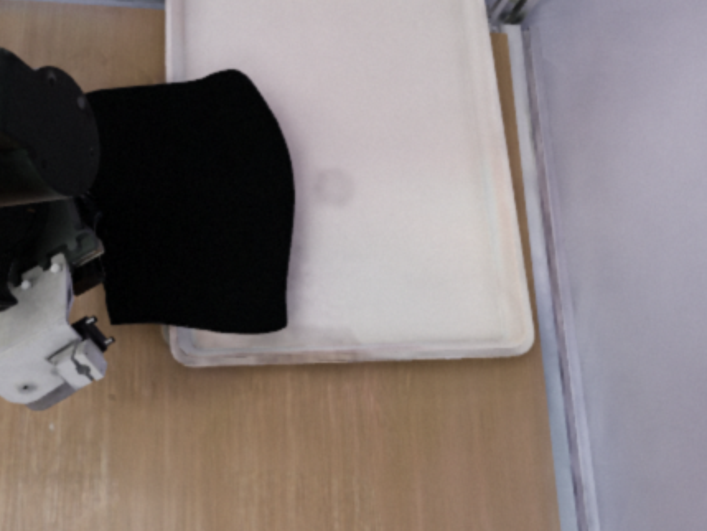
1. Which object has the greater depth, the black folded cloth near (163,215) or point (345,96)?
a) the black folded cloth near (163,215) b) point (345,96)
b
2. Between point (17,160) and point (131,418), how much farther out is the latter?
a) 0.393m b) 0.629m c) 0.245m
c
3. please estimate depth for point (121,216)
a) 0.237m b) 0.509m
b
